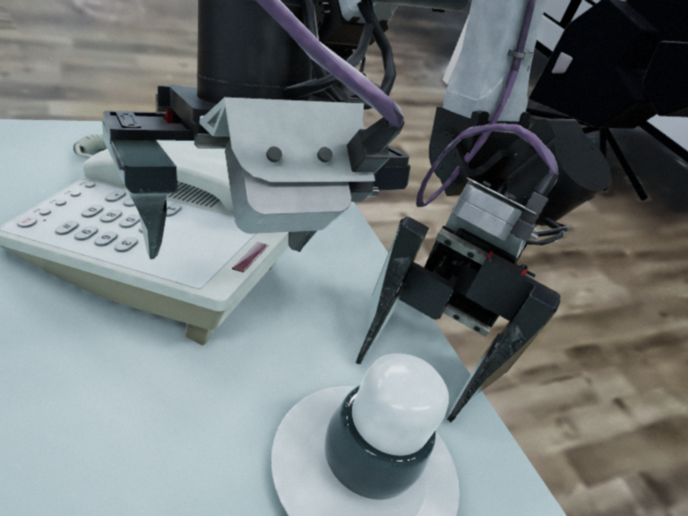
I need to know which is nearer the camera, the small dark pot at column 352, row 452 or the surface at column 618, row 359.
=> I'd say the small dark pot at column 352, row 452.
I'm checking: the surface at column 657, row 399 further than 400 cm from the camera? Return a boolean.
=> false
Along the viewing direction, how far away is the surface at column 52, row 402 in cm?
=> 39.7 cm.
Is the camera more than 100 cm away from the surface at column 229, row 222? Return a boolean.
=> false
